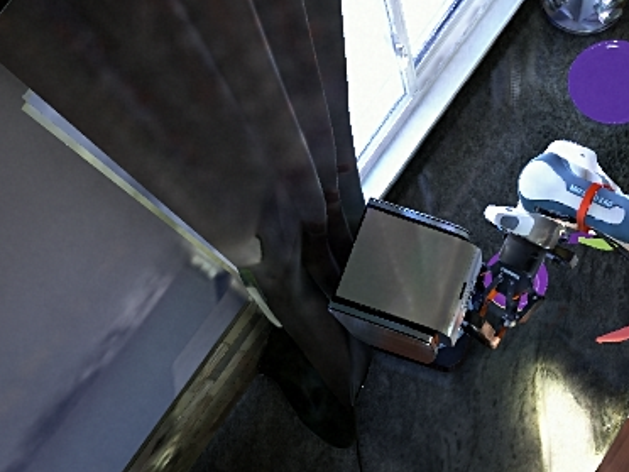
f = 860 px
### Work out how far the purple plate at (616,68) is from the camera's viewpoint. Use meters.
1.8 m

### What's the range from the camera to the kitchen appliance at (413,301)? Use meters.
1.4 m

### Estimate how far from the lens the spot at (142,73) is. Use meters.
0.8 m

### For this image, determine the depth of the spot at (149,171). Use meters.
0.9 m

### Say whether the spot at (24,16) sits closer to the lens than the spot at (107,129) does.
yes

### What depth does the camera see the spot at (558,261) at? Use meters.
1.5 m

